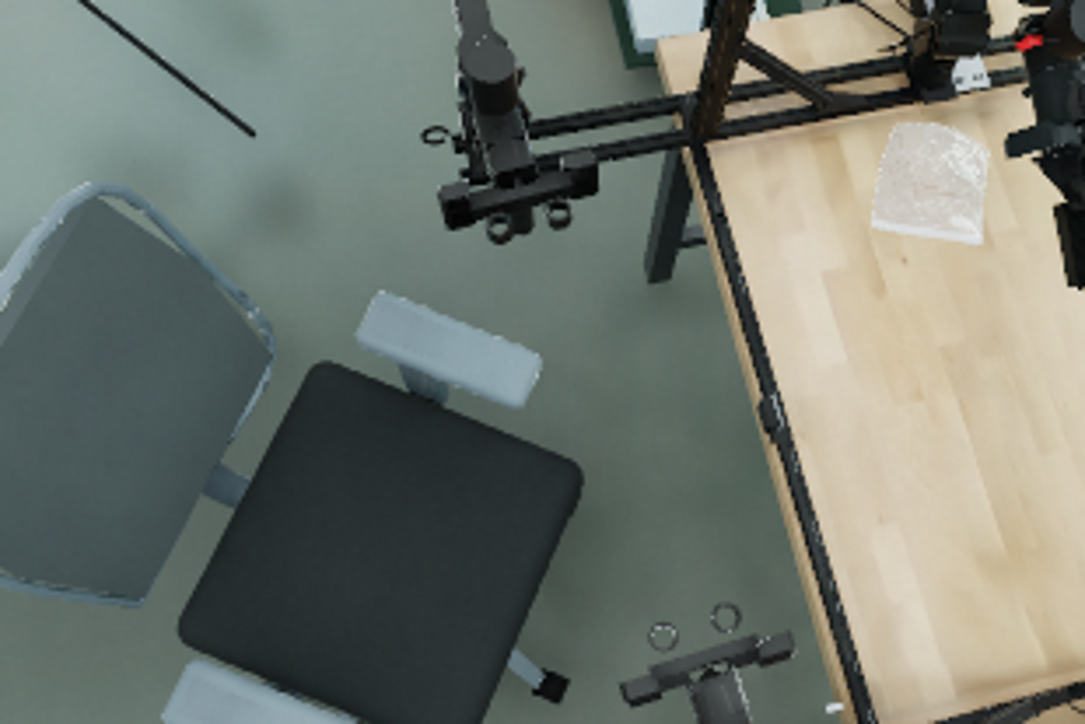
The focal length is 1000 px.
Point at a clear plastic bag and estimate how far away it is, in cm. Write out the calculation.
Position in the image: (932, 190)
Edges: (926, 237), (941, 126)
Size in pixels = sqrt((941 - 926)^2 + (237 - 126)^2) = 112 px
True size: about 15.5 cm
Depth = focal length * true size / size in pixels = 1000 * 15.5 / 112 = 138.4 cm
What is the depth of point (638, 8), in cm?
218.7
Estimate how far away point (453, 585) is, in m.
1.510
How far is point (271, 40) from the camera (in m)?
2.250
